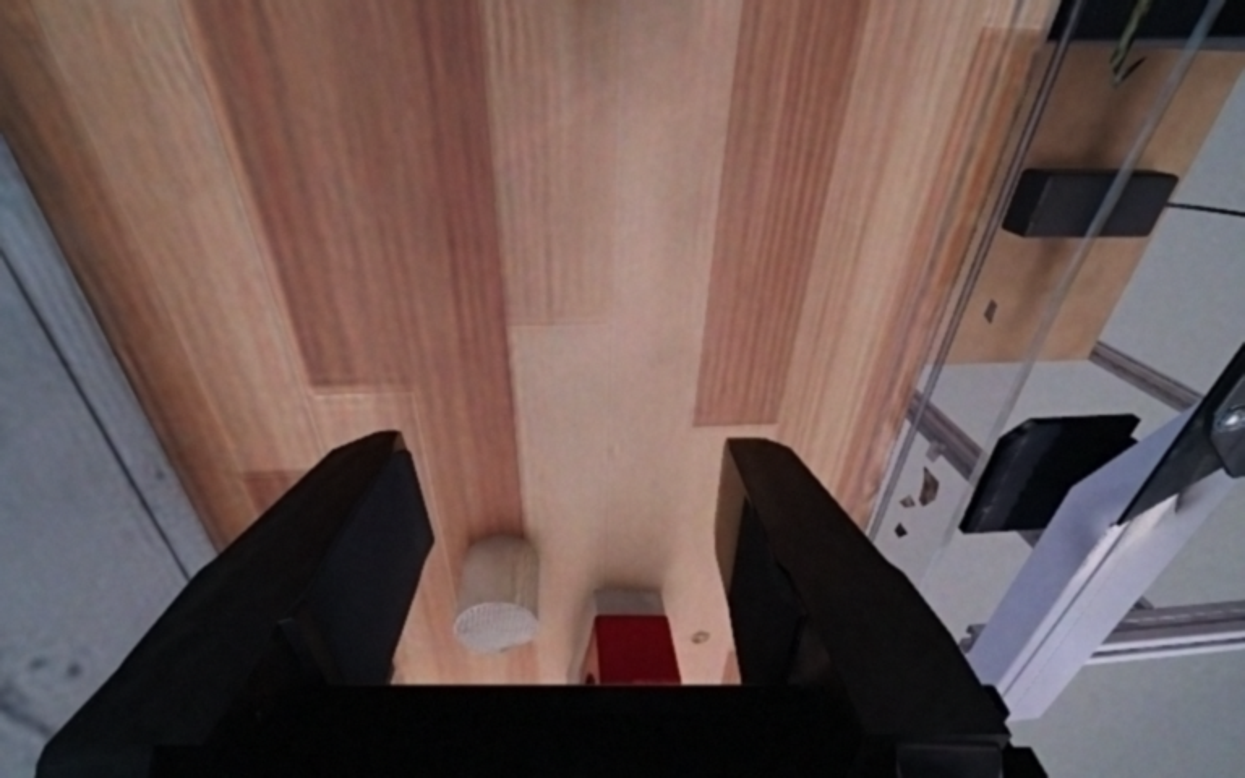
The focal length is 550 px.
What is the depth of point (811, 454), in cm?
20.1
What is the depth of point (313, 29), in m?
0.119
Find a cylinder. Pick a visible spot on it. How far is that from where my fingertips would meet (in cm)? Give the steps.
Where the fingertips would meet: at (572, 487), depth: about 9.5 cm
Cylinder: at (504, 597), depth: about 18.1 cm
Ahead = object depth - fingertip depth = 18.1 - 9.5 = 8.6 cm
Right of the fingertips: about -3.0 cm
Down from the fingertips: about 5.2 cm
Total distance = sqrt(ahead^2 + right^2 + down^2) = sqrt(8.6^2 + (-3.0)^2 + 5.2^2) = 10.5 cm
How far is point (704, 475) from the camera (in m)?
0.200
